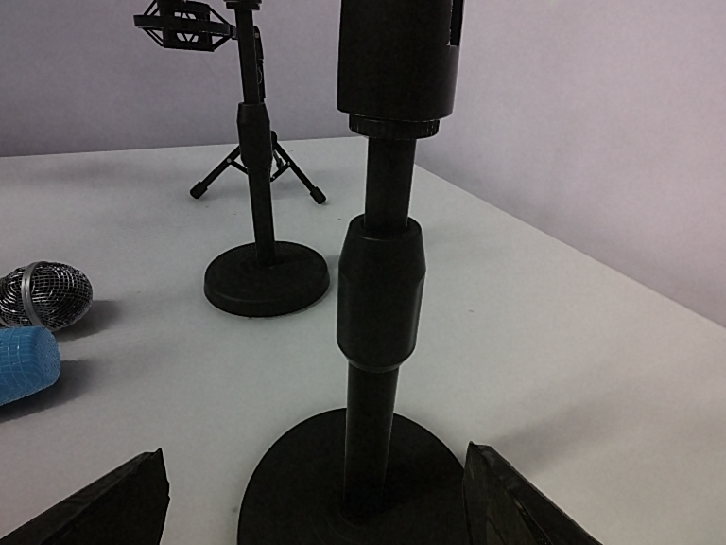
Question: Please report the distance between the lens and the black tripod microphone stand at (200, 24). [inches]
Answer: about 14.5 inches

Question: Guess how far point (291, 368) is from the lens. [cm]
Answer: about 25.9 centimetres

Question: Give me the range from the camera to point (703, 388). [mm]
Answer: about 264 millimetres

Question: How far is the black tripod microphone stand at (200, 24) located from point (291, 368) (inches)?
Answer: about 13.5 inches

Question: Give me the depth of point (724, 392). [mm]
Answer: about 262 millimetres

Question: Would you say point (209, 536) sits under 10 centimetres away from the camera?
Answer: no

